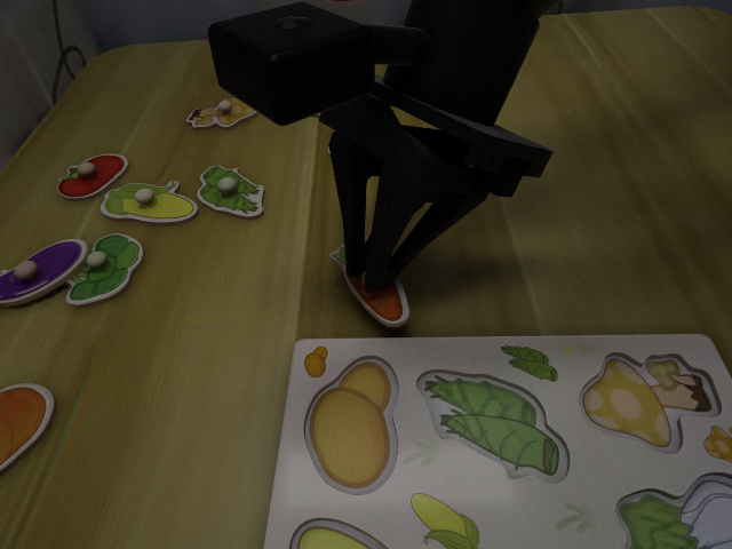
Is the spot at pixel (565, 102) farther from the camera than the spot at pixel (371, 118), or is it the other way around?
Answer:
spot at pixel (565, 102)
Is the spot at pixel (230, 224) farther from the camera than the spot at pixel (348, 526), or is it the other way around?
Answer:
spot at pixel (230, 224)
Is the spot at pixel (663, 166) farther from the camera than the spot at pixel (627, 329), or is it the other way around?
Answer:
spot at pixel (663, 166)
Could you tell me how far apart the spot at pixel (371, 118) and the spot at pixel (348, 526) really are in cm?
Answer:
18.0
What's the spatial distance between the spot at pixel (627, 329) and the spot at pixel (230, 224) in cm?
Answer:
26.7
What's the depth of the spot at pixel (651, 182) in this frame in cm?
Answer:
35.5
need distance the spot at pixel (651, 182) to the spot at pixel (663, 166)
Use cm.
Answer:
2.4
